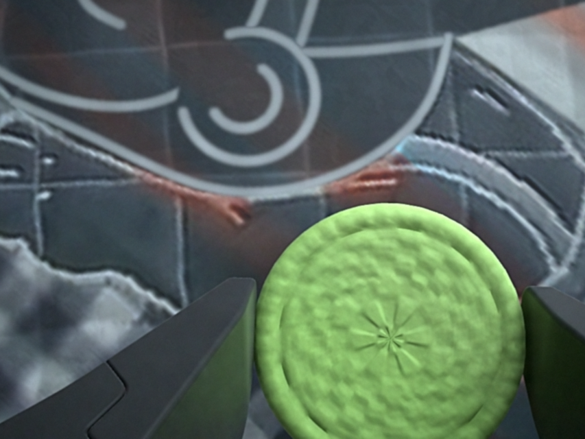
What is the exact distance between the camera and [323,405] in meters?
0.10

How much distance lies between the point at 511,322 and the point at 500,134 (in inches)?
2.84

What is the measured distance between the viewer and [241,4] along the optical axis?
0.561 ft

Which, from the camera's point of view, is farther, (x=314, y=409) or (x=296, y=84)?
(x=296, y=84)

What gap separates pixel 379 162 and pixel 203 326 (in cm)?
8.8

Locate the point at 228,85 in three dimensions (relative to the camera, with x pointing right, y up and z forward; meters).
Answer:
(-0.015, 0.032, 0.168)

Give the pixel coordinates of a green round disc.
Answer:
(362,342)

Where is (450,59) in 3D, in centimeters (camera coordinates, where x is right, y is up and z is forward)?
(3.8, 3.8, 16.7)

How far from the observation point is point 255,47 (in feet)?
0.56

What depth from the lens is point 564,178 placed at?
0.533 ft

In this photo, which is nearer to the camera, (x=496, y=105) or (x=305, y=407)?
(x=305, y=407)

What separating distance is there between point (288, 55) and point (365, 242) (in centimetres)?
7.7

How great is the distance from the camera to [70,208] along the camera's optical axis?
0.17 meters

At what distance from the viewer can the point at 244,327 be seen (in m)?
0.09

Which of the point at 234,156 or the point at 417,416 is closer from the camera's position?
the point at 417,416

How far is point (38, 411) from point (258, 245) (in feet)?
0.33

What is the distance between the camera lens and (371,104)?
0.17 metres

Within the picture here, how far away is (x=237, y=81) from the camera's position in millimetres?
168
